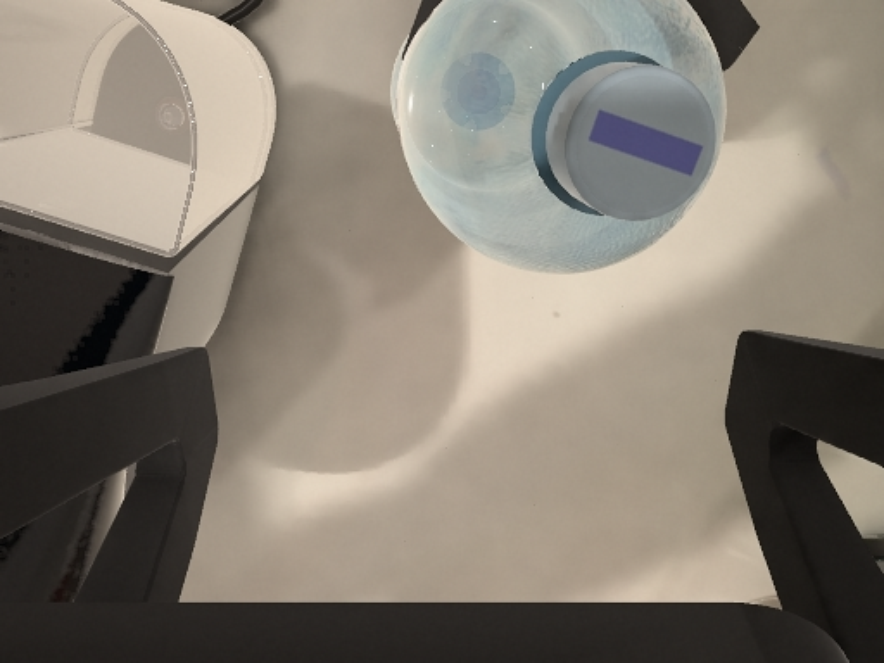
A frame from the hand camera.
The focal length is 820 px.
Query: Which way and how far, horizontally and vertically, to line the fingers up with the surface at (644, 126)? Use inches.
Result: Right by 1.3 inches / up by 0.9 inches
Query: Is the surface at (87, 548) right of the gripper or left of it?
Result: Left
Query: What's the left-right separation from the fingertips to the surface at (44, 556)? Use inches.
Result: Left by 4.6 inches
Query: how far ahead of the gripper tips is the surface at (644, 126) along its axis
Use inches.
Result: 2.0 inches
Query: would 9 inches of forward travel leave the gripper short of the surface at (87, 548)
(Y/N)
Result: N
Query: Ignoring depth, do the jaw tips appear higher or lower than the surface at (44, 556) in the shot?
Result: Higher
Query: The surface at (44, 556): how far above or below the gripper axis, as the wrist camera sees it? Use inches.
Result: Down by 4.1 inches
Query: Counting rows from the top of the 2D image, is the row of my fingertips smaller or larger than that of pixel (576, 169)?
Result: Larger
